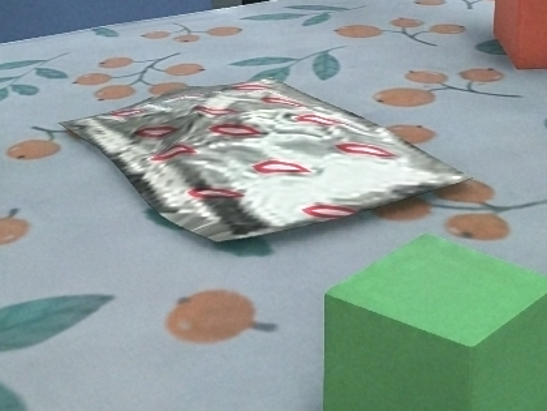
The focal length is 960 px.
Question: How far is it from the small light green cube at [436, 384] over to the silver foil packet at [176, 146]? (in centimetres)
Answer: ~20.1 cm

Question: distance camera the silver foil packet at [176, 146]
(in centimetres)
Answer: Roughly 37.2 cm from the viewpoint.

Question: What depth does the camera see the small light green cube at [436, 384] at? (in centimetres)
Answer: About 19.2 cm from the camera.

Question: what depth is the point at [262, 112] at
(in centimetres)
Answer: Looks like 40.2 cm.

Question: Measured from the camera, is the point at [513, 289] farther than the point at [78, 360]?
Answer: no

